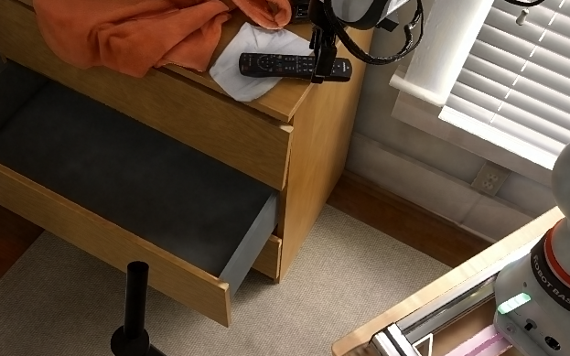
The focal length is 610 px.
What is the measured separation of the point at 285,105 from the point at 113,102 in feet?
1.559

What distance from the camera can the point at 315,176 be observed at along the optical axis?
1.589m

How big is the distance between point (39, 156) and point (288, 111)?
0.753 m

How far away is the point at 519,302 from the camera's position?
0.873m

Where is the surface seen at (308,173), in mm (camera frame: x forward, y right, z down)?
(1499, 58, -11)

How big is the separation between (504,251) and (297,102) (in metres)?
0.447

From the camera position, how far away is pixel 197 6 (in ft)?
3.884

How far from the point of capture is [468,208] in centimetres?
184.9

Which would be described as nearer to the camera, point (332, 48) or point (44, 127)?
point (332, 48)

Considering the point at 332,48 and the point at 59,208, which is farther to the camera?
the point at 59,208

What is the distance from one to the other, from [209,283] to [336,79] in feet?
1.534

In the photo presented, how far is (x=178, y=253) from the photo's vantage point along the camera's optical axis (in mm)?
1426

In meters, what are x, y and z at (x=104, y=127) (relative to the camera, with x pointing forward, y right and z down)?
(1.606, -0.473, -0.132)

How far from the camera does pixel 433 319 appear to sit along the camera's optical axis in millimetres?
920

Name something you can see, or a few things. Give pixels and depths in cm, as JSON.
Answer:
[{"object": "black remote control", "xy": [262, 62], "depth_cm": 114.8}]

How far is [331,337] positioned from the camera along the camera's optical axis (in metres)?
1.685

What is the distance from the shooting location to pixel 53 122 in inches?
63.03

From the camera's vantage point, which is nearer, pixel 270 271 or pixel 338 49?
pixel 338 49
